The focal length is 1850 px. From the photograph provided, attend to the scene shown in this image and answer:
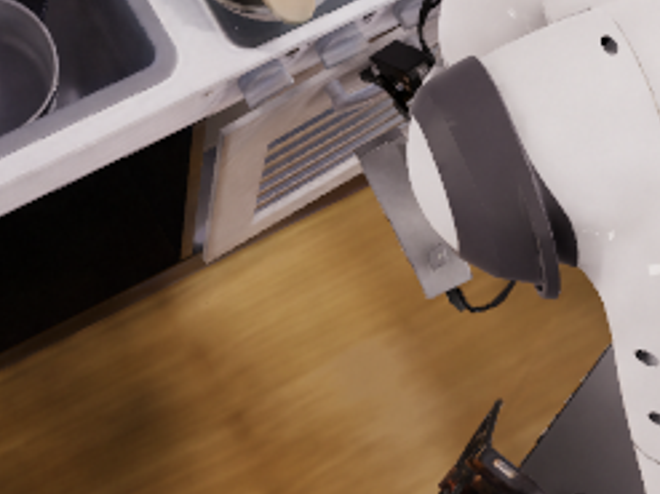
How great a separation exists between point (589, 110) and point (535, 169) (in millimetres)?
36

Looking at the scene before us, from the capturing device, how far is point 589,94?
84.3cm

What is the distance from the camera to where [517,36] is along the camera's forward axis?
92.9 centimetres

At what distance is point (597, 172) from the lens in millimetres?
840

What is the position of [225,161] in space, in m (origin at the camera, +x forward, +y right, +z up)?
(1.533, -0.086, 0.071)

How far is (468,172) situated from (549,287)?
0.067 metres

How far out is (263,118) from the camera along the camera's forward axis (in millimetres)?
1495

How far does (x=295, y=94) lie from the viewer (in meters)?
1.494

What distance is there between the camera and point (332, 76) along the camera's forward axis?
1507 millimetres

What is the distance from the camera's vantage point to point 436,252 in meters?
1.400

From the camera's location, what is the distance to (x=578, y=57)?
0.852m

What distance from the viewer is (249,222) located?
68.40 inches

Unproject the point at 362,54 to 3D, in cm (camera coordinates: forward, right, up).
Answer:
(151.2, 2.6, 15.7)

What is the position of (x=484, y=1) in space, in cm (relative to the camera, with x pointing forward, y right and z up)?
(93.4, 7.8, 12.4)
